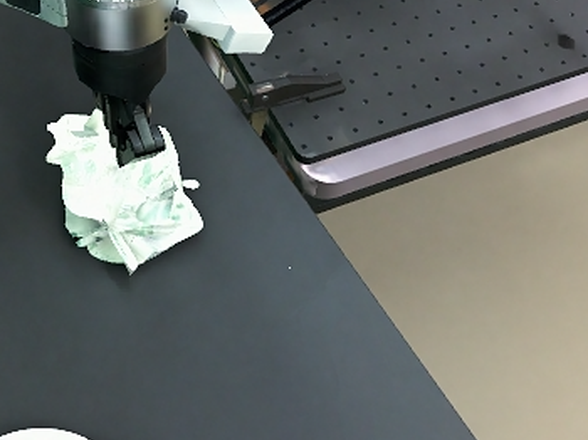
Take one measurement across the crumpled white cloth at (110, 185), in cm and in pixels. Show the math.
True span ≈ 11.8 cm
Endpoints: (65, 213), (174, 148)
Span in pixels = √((174 - 65)² + (213 - 148)²) = 127 px
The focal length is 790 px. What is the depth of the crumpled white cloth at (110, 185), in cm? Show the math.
Distance = focal length · true span / span in pixels = 790 · 11.8 / 127 = 73.4 cm
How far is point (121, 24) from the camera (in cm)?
53.8
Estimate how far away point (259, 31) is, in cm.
58.2
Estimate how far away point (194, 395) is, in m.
0.66
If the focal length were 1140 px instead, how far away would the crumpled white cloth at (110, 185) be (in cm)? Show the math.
Distance = focal length · true span / span in pixels = 1140 · 11.8 / 127 = 105.9 cm
